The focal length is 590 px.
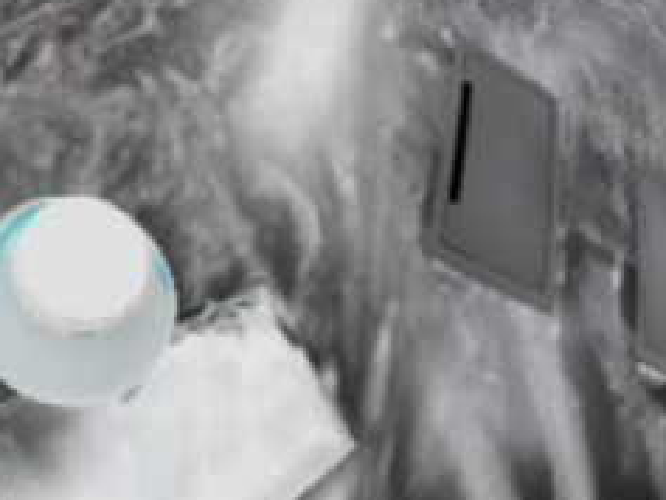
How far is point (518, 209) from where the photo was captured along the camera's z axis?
0.477 meters

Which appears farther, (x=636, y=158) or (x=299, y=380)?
(x=636, y=158)

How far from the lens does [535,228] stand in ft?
1.576

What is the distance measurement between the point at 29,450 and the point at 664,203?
64.4 centimetres

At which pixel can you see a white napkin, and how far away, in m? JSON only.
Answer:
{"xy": [125, 470], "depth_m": 0.277}

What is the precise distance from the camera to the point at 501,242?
457mm

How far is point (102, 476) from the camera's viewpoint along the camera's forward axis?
271 mm

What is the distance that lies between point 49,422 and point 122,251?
0.657 feet

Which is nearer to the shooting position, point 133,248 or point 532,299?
point 133,248

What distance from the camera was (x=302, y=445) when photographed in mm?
323

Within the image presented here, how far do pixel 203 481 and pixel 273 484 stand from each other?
0.130ft

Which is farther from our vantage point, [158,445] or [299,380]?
[299,380]

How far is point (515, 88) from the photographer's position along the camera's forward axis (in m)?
0.524

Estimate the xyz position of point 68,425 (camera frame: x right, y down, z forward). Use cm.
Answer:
(-13.1, 9.4, 27.3)

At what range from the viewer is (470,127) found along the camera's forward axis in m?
0.477

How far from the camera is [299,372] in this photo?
13.53 inches

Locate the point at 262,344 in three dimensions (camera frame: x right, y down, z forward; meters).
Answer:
(-0.038, 0.053, 0.329)

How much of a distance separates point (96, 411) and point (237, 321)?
3.62 inches
